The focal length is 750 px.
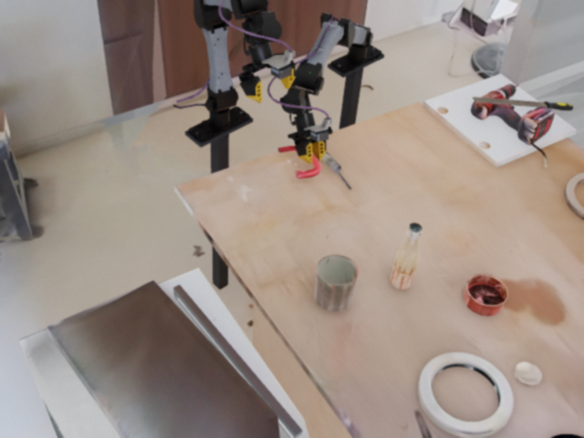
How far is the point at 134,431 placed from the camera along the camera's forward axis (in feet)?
5.24

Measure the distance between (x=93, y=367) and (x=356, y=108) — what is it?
151.7 centimetres

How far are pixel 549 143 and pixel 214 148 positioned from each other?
1.07 meters

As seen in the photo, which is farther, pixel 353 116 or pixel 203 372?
pixel 353 116

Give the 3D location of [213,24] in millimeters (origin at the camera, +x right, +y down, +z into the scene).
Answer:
(-223, -550, 2126)

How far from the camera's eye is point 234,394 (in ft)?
5.55

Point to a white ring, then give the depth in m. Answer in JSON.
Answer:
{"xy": [433, 409], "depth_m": 1.678}

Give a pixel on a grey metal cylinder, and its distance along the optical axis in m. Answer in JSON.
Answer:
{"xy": [343, 275], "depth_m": 1.818}

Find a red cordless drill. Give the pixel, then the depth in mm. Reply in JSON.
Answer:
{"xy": [529, 133], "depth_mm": 2336}

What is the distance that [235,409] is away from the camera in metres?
1.66

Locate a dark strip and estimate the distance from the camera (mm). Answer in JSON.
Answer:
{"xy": [218, 337], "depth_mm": 1799}

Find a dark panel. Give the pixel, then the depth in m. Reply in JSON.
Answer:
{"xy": [183, 372], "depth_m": 1.723}

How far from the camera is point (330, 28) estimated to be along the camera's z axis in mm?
2247

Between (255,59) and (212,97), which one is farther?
(212,97)

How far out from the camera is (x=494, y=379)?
1744mm

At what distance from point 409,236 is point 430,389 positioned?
0.36 meters

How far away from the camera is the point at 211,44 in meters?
2.16

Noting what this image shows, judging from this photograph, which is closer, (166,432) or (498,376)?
(166,432)

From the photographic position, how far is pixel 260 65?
1.93 m

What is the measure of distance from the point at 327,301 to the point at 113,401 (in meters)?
0.55

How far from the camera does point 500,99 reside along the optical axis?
243.4 cm

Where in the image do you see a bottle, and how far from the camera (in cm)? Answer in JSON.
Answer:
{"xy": [401, 266], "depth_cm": 187.6}

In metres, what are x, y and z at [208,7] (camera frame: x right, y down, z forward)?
(-0.233, -0.589, 2.100)
